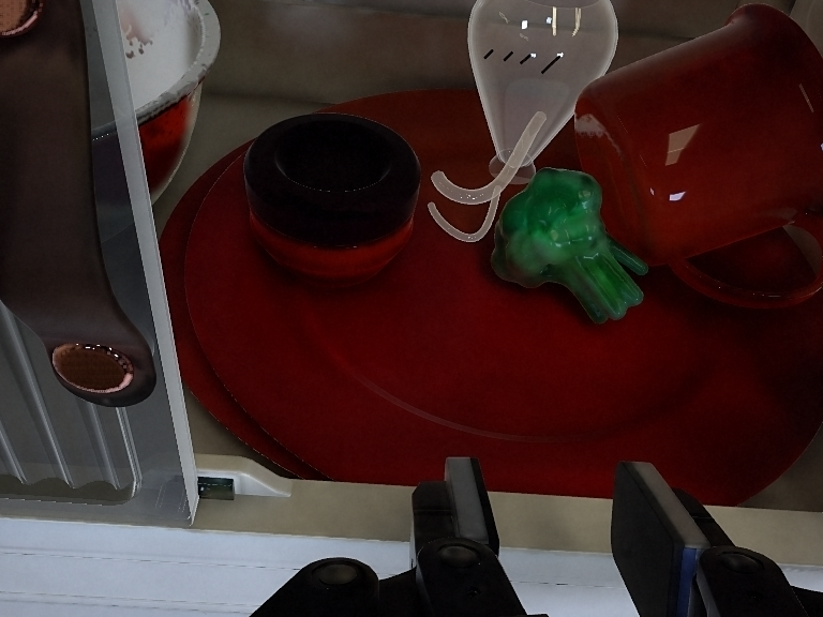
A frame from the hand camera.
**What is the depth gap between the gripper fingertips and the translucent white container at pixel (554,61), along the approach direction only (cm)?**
Approx. 16.0cm.

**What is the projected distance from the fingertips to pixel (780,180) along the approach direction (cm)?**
Still 12.6cm.

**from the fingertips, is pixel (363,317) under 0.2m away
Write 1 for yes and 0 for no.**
1

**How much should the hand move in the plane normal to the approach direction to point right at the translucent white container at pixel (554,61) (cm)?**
Shift 3.3cm right and 10.4cm up.

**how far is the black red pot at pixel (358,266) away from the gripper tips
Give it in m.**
Something like 0.150m.

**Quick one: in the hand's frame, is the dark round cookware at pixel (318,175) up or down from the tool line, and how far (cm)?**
Move the gripper 6.2cm up.

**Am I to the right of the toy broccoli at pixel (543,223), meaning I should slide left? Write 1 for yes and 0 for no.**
0

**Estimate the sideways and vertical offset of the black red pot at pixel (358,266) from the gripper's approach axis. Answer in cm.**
Go 4.2cm left and 2.9cm up.

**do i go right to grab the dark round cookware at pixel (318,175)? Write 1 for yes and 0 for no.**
0

